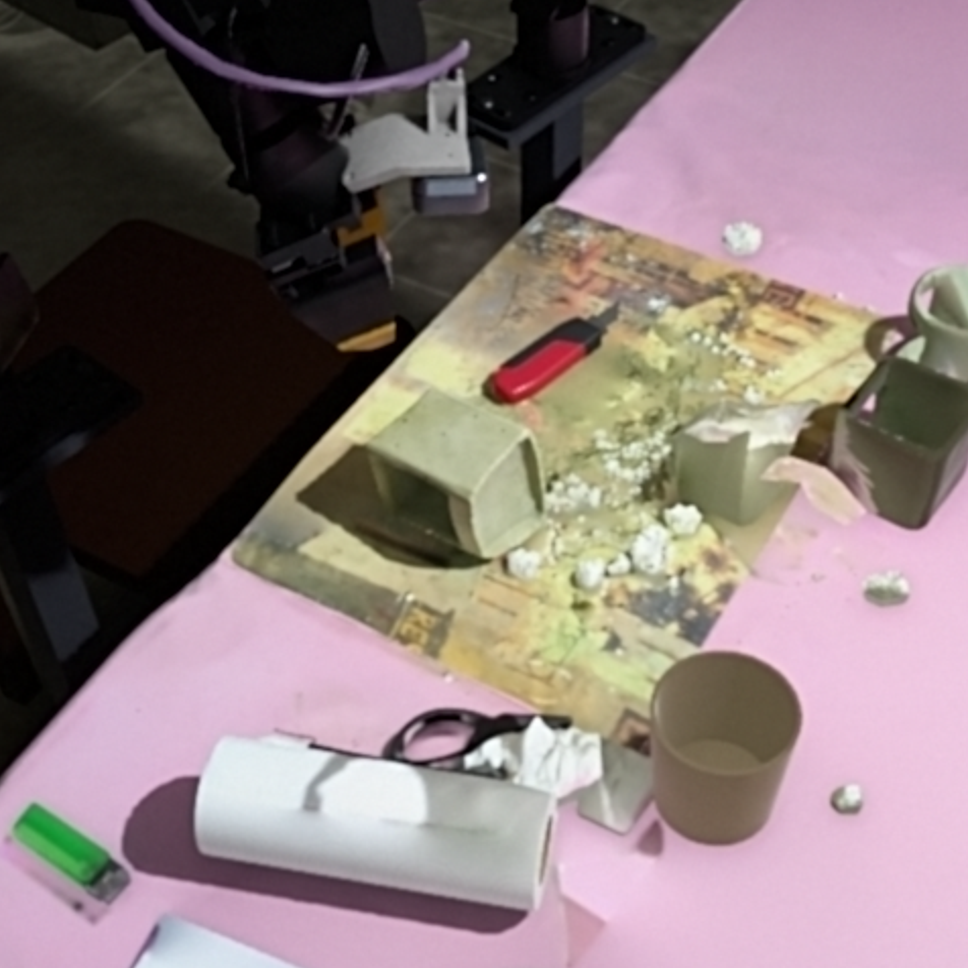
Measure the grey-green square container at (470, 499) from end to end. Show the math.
True size ≈ 12.8 cm
Edges: (379, 431), (546, 514)
Size in the image = sqrt((546 - 379)^2 + (514 - 431)^2) = 186 px
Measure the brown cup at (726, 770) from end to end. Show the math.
True size ≈ 11.2 cm
Edges: (726, 651), (726, 845)
Size in the image = 845 - 651 = 194 px
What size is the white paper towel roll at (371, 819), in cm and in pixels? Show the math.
True size ≈ 19.6 cm
Edges: (199, 790), (551, 851)
Size in the image = sqrt((551 - 199)^2 + (851 - 790)^2) = 357 px
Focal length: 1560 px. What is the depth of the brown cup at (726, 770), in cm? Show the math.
Depth = focal length * true size / size in the image = 1560 * 11.2 / 194 = 90.1 cm
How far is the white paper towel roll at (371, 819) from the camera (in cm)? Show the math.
Depth = focal length * true size / size in the image = 1560 * 19.6 / 357 = 85.6 cm
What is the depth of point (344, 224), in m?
0.84
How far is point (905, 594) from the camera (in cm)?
100.3
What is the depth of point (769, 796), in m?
0.87
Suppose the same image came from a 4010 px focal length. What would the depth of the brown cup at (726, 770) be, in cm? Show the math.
Depth = focal length * true size / size in the image = 4010 * 11.2 / 194 = 231.5 cm
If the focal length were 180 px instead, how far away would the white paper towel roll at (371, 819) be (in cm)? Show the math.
Depth = focal length * true size / size in the image = 180 * 19.6 / 357 = 9.9 cm
